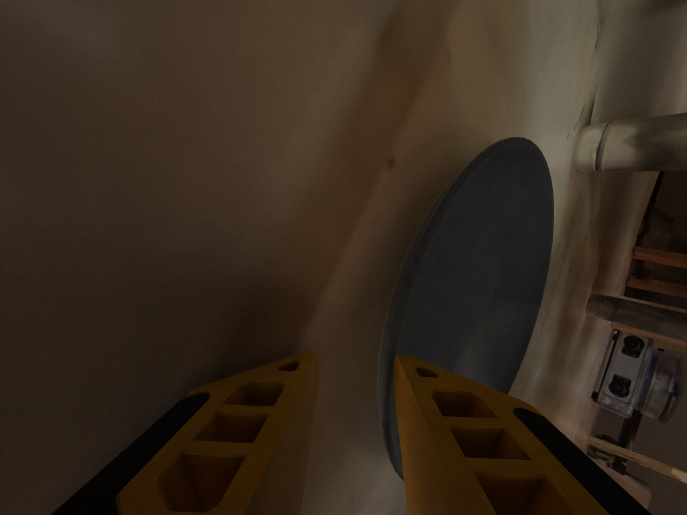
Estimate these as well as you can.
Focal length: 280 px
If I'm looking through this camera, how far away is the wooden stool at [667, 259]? Looks like 1.050 meters.
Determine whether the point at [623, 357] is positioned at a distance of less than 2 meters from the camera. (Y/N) Y
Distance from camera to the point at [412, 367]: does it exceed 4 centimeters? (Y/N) Y
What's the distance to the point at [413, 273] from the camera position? Looks like 0.089 meters.
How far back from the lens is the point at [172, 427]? Looks like 0.054 meters.
